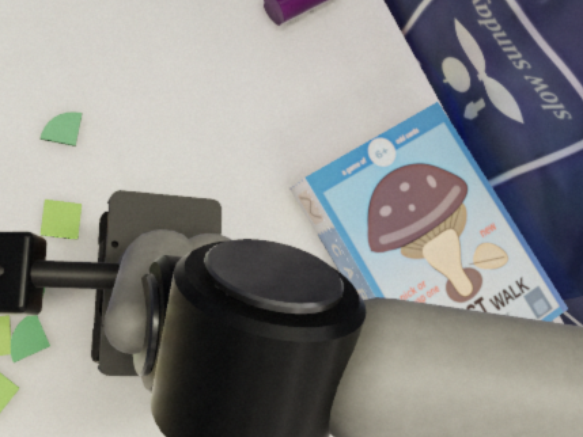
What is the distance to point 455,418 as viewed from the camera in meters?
0.22

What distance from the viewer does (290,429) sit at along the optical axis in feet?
0.71

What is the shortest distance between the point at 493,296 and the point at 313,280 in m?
0.34

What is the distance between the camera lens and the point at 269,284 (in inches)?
8.61

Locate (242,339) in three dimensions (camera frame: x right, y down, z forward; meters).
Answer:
(-0.015, 0.035, 0.204)

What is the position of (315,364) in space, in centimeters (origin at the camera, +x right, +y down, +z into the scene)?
(0.7, 4.3, 21.1)

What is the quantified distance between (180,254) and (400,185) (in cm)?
25.4

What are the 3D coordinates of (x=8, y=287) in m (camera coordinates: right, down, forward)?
(-0.142, 0.035, 0.346)

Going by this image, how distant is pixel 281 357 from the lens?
8.10 inches

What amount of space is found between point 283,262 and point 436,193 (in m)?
0.33

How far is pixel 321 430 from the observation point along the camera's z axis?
22.9cm

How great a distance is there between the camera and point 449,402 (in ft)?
0.72

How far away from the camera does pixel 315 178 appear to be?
20.36 inches

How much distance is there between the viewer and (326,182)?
519mm

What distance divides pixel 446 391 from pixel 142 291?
12.9 cm

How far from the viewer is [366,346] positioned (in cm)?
22.5
